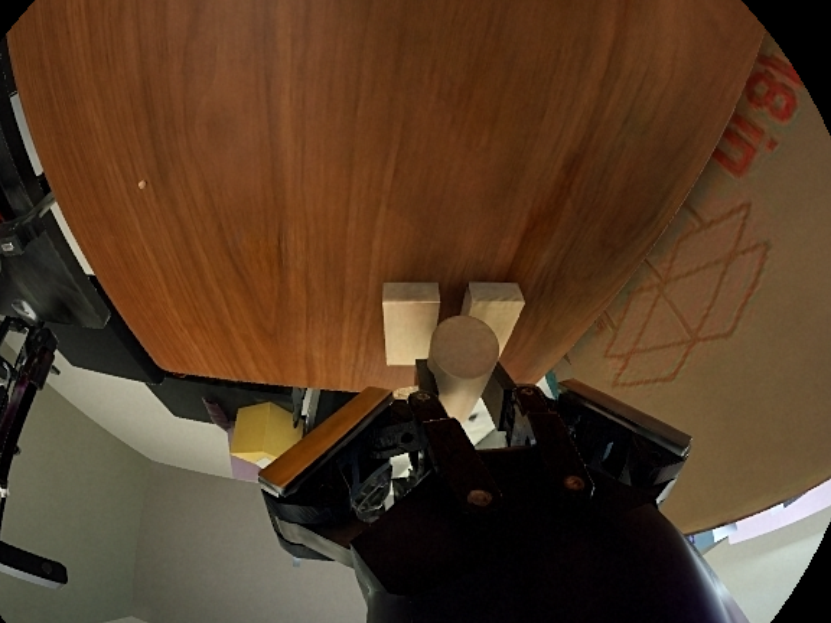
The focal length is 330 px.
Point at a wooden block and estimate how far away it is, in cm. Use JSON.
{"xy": [400, 316], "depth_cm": 17.0}
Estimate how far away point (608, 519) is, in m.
0.037
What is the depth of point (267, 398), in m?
1.088
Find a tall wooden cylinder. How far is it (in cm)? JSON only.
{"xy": [465, 355], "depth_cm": 14.1}
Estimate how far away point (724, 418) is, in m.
0.114
